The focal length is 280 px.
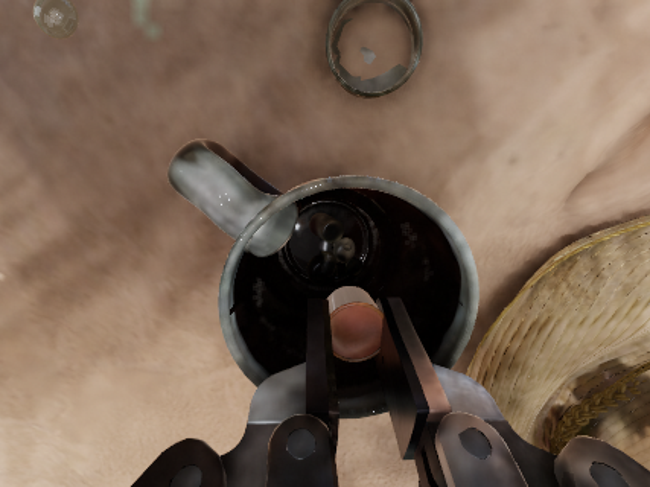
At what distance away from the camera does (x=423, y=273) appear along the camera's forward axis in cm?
10.8

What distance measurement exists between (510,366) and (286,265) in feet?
0.44

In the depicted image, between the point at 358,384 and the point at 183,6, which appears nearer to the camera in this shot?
the point at 358,384

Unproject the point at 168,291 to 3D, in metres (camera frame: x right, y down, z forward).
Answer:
(-0.093, 0.028, 0.158)

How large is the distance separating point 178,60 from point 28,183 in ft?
0.35

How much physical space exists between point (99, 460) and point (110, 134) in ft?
0.74

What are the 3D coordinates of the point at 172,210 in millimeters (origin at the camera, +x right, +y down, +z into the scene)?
(-86, -18, 150)

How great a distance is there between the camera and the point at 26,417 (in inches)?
6.97

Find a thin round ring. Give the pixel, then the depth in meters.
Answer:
(388, 81), 0.145 meters

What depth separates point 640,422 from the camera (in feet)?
0.50

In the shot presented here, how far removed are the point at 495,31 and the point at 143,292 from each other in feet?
0.78

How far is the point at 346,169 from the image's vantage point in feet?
0.50

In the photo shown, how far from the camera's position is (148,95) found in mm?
137

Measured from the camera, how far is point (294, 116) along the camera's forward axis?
5.63 inches

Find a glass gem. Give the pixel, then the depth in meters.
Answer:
(44, 12), 0.121 meters

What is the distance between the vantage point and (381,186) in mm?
70

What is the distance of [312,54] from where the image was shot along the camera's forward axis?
137 mm

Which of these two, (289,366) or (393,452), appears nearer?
(289,366)

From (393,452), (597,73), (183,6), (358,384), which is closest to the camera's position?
(358,384)

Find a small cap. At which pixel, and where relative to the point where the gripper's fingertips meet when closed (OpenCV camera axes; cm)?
[350,311], offset (-0.1, -0.6, -1.1)
